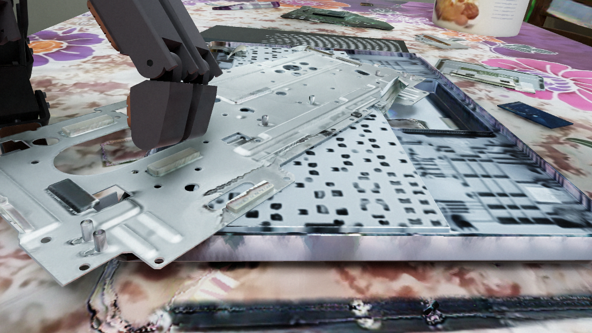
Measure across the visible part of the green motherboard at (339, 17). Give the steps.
Physical size ≈ 17.3 cm
Endpoints: (290, 11), (388, 23)
Size in pixels = √((388 - 290)² + (23 - 11)²) = 99 px
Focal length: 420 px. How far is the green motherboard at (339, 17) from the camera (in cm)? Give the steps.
Distance = focal length × physical size / size in pixels = 420 × 17.3 / 99 = 73.4 cm
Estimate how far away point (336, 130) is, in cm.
24.9
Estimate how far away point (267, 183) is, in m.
0.189
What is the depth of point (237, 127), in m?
0.243
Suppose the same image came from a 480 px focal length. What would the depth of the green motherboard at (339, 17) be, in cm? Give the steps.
Distance = focal length × physical size / size in pixels = 480 × 17.3 / 99 = 83.9 cm
